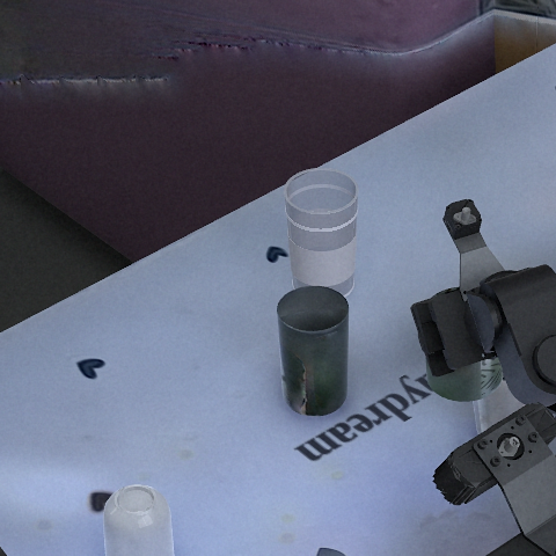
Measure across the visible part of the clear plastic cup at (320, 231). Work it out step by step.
Real size ≈ 6.9 cm
Edge pixels: (287, 230), (356, 233)
Size in pixels = √((356 - 287)² + (233 - 230)²) = 69 px
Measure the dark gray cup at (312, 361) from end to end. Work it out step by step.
Real size ≈ 12.7 cm
Edge pixels: (312, 286), (312, 416)
Size in pixels = 416 - 286 = 130 px
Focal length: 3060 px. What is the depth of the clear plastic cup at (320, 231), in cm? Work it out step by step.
Distance from the camera = focal length · real size / size in pixels = 3060 · 6.9 / 69 = 306.0 cm
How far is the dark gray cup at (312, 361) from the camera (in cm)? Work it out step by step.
Distance from the camera = focal length · real size / size in pixels = 3060 · 12.7 / 130 = 298.9 cm
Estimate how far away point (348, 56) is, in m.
3.627
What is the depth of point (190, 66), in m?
3.884
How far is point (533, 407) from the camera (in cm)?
217.7
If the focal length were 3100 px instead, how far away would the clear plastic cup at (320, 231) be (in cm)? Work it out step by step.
Distance from the camera = focal length · real size / size in pixels = 3100 · 6.9 / 69 = 310.0 cm
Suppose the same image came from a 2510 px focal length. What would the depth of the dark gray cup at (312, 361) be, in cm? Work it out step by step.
Distance from the camera = focal length · real size / size in pixels = 2510 · 12.7 / 130 = 245.2 cm
